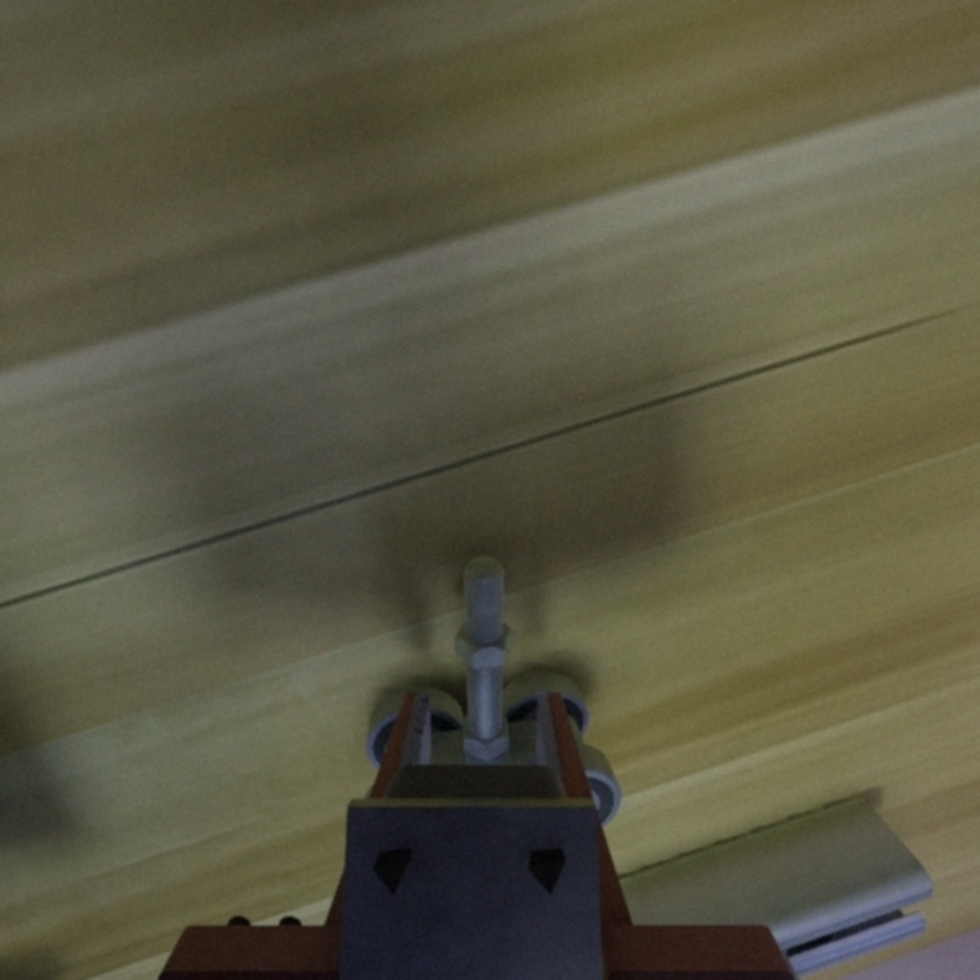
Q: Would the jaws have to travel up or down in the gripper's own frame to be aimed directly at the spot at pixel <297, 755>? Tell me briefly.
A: You'd move down.
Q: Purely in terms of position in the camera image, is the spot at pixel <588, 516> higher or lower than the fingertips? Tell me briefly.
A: The spot at pixel <588, 516> is higher in the camera image.
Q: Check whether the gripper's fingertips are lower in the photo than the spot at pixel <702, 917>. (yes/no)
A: No.
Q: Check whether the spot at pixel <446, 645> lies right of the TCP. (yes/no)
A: No.
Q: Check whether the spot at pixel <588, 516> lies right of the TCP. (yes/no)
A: Yes.
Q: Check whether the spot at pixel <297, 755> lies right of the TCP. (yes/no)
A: No.
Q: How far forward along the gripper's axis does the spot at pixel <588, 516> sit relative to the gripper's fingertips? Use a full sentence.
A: The forward distance from the fingertips along the tool axis to the spot at pixel <588, 516> is 3.1 cm.
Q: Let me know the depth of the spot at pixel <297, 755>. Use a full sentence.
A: The range from the camera to the spot at pixel <297, 755> is 18.7 cm.
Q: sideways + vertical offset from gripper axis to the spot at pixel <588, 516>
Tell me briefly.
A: You'd move 3.4 cm right and 5.3 cm up.
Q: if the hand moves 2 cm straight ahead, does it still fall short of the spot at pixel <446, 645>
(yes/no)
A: Yes.
